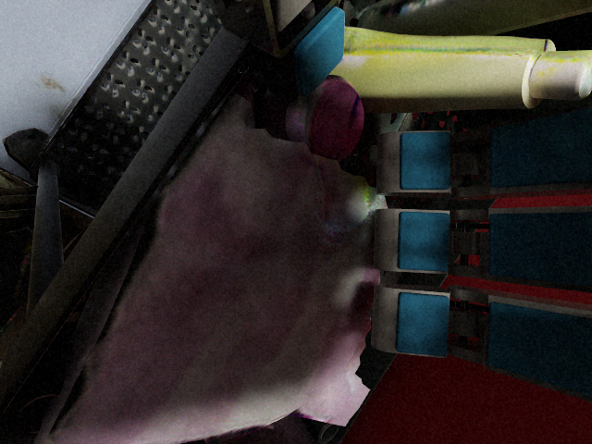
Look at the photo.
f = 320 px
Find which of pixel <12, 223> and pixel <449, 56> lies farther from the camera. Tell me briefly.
Pixel <12, 223> sits farther back.

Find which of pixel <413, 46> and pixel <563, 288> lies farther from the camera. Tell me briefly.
Pixel <413, 46> sits farther back.

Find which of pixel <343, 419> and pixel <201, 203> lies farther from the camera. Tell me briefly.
Pixel <343, 419> sits farther back.

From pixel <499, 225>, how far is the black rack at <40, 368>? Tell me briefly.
About 16.7 centimetres apart.

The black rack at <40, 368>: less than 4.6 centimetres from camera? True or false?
false

